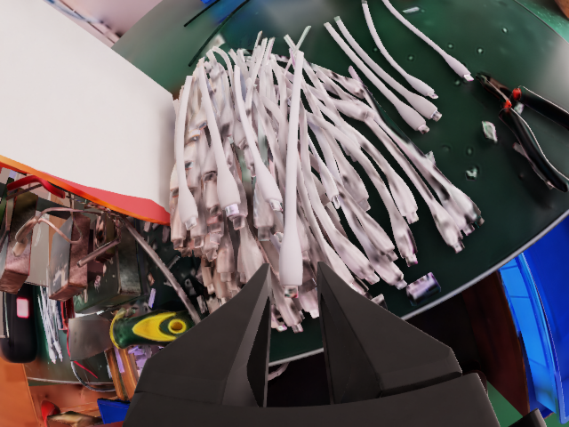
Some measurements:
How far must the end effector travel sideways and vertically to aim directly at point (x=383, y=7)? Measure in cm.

11.7 cm right and 19.2 cm up

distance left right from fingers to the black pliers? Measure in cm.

17.8 cm right

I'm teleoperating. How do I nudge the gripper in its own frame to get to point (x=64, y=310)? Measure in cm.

36.1 cm left, 19.7 cm down and 9.3 cm forward

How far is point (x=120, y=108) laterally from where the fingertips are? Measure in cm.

15.7 cm left

